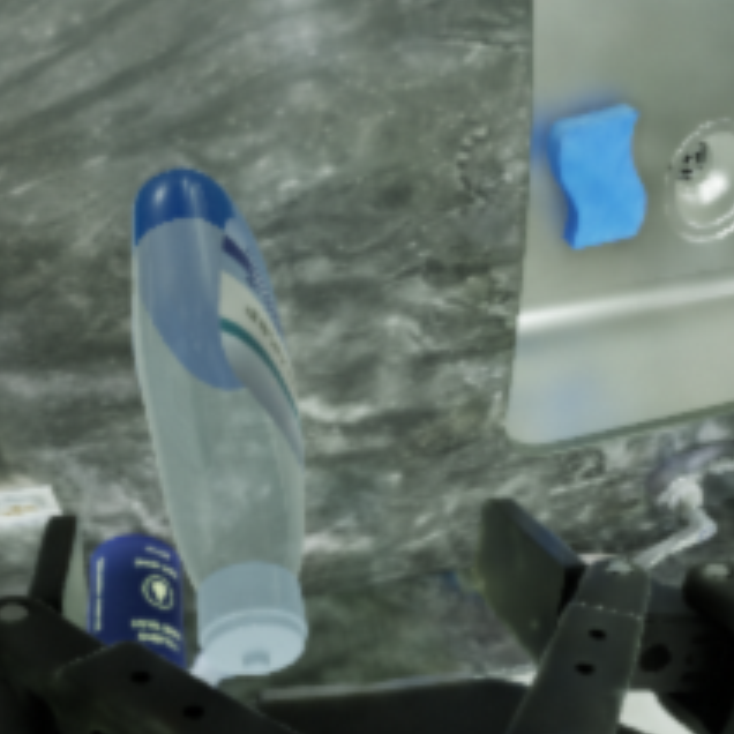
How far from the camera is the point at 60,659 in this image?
90 mm

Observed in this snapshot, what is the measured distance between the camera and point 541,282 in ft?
2.129

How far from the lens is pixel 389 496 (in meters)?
0.550

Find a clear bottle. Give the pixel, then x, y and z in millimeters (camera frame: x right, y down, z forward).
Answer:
(251, 604), at (-31, 66, 208)

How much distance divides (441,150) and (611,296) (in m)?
0.336

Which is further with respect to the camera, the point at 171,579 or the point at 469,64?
the point at 171,579

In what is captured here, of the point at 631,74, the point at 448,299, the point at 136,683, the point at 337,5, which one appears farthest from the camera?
the point at 631,74

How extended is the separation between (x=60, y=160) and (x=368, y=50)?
0.159 meters

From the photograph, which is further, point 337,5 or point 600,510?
point 600,510

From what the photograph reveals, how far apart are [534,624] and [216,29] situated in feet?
0.952

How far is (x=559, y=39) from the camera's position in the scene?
0.519 meters

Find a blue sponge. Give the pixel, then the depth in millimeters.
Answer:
(597, 212), 596 millimeters

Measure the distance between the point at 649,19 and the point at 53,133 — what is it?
1.444ft

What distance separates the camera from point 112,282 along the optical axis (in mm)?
392

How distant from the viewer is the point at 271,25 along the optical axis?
33.1cm

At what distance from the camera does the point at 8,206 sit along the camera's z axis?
0.350 m

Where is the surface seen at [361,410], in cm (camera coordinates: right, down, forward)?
(-0.3, 2.7, 49.1)

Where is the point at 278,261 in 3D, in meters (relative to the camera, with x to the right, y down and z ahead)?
(-0.047, -0.056, 0.410)

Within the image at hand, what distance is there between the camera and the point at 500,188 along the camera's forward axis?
41.5 centimetres
